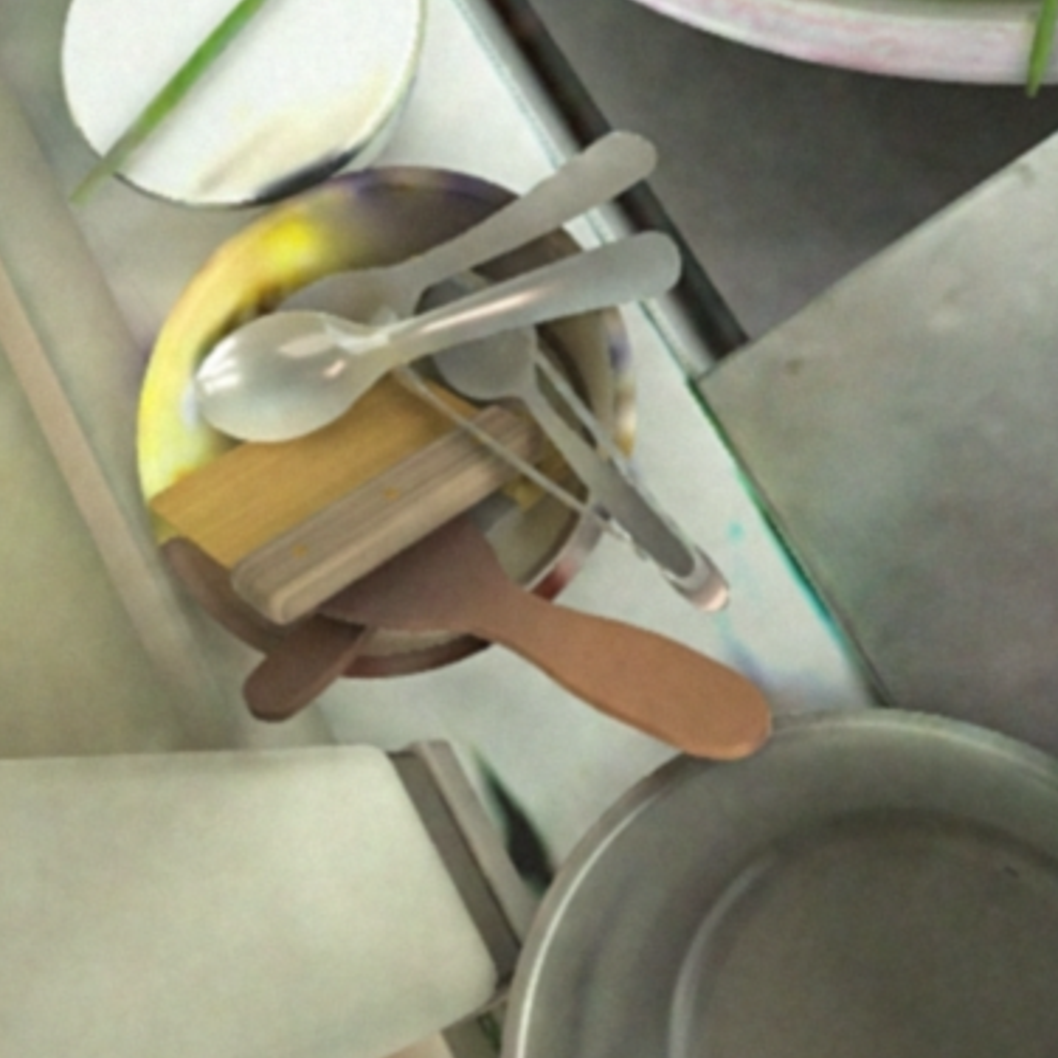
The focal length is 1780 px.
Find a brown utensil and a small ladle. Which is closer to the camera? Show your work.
Brown utensil: at (294, 659), depth ≈ 56.0 cm
Small ladle: at (240, 381), depth ≈ 63.2 cm
Comparison: 56.0 < 63.2
Closer to the camera: brown utensil
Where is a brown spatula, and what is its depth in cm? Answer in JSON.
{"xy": [671, 676], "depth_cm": 50.1}
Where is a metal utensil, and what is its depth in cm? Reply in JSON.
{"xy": [510, 223], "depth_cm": 58.5}
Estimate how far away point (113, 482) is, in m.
0.603
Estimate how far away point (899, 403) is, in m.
0.591
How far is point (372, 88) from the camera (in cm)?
62.0
